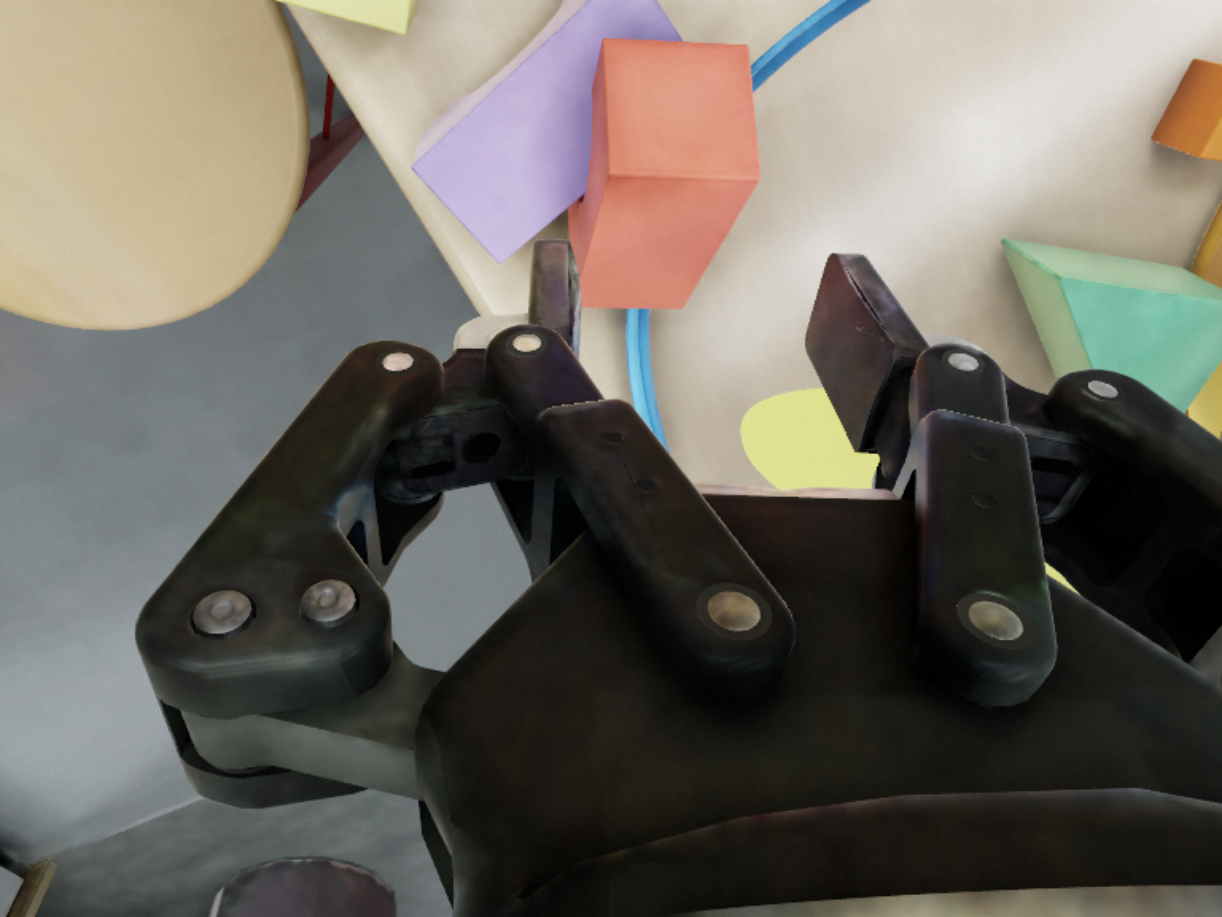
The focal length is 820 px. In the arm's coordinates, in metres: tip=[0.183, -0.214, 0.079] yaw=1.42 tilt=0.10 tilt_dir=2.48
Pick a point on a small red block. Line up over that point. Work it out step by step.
Small red block: pixel (681, 136)
Spot straight below the gripper: (652, 210)
Gap right in the picture ≈ 0.004 m
Gap up in the picture ≈ 0.019 m
Picture right, in the arm's axes = (cos(yaw), sin(yaw)) = (cos(1.42), sin(1.42)) = (0.150, 0.989)
Picture up, in the arm's axes = (-sin(yaw), cos(yaw)) = (-0.989, 0.150)
Move = gap right · picture right + gap up · picture up = 0.004 · (0.150, 0.989) + 0.019 · (-0.989, 0.150) = (-0.018, 0.007) m
New position = tip + move = (0.183, -0.214) + (-0.018, 0.007) = (0.165, -0.207) m
Distance to move = √((-0.018)² + 0.007²) = 0.019 m
Lined up before the move (within 0.02 m)? 0.019 < 0.02, so yes
